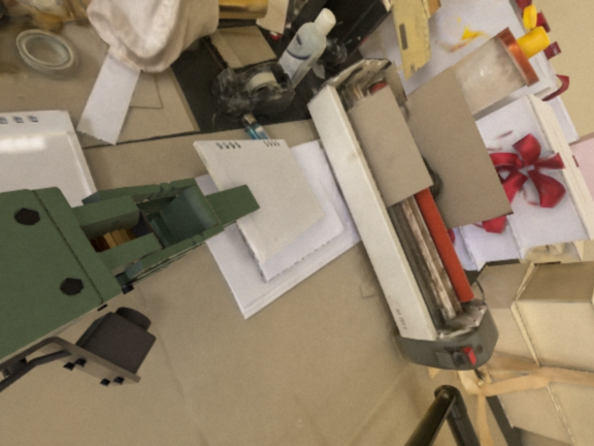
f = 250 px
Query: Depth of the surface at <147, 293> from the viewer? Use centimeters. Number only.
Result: 21.2
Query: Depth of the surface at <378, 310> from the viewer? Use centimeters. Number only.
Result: 37.2
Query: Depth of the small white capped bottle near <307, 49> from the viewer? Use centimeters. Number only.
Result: 32.2
